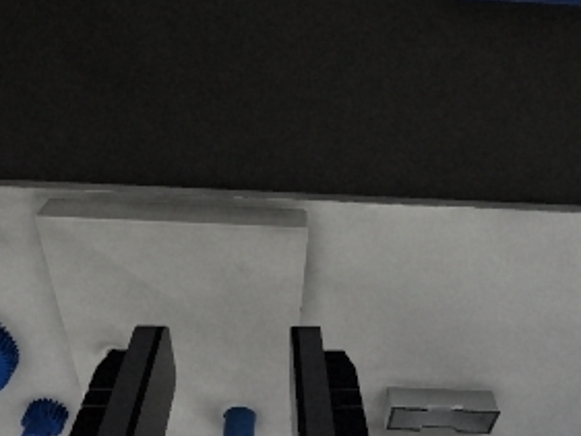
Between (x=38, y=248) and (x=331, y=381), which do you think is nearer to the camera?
(x=331, y=381)

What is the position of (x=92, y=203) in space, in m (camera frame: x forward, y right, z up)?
(0.193, -0.079, 0.006)

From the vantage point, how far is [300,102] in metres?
0.181

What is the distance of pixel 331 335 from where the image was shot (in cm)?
23.8

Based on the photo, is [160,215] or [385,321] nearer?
[160,215]

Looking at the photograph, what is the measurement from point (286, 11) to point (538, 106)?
97mm

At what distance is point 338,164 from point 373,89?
0.031 meters

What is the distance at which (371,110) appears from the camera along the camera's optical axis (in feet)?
0.602

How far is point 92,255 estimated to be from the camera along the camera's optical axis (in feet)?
0.635

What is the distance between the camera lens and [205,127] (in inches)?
7.33

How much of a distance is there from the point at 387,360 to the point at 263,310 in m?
0.077

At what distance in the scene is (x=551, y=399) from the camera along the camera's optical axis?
0.866ft

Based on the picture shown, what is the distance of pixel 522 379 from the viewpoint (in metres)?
0.255

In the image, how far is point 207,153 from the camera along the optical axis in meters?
0.192

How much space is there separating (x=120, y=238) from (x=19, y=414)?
0.156 m

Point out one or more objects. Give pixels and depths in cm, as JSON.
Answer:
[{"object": "small blue gear", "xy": [44, 412], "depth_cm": 25.5}]

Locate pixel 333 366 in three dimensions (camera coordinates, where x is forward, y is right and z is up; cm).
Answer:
(10.7, 0.9, -3.2)
